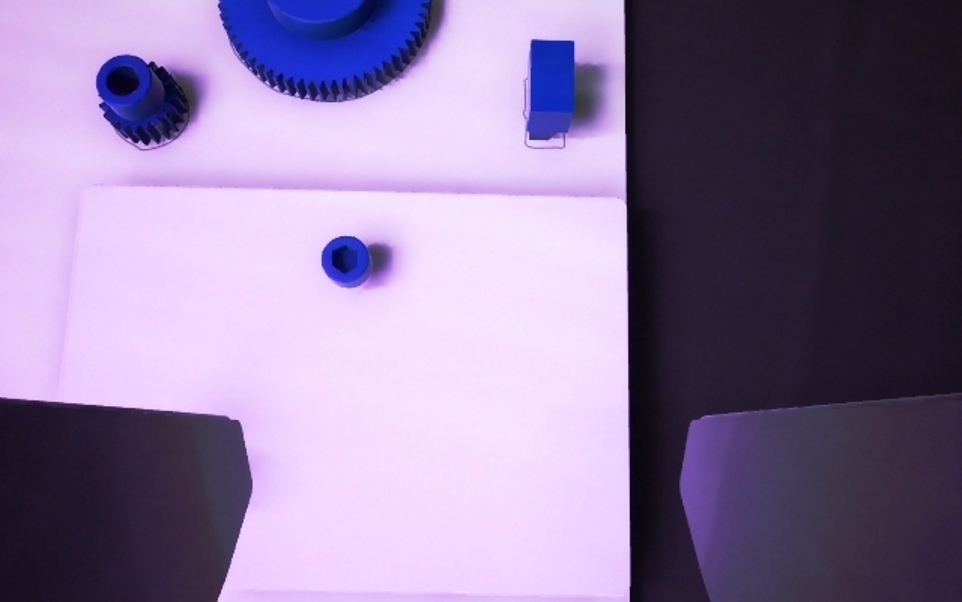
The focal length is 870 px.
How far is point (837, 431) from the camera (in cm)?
6.5
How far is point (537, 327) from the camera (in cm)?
23.4
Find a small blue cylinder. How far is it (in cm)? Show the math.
Pixel: (344, 264)
Endpoints: (321, 262), (372, 262)
Size in pixels = 372 - 321 = 51 px
Real size ≈ 1.3 cm
Depth = focal length × real size / size in pixels = 870 × 1.3 / 51 = 22.2 cm
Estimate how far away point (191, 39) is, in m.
0.263
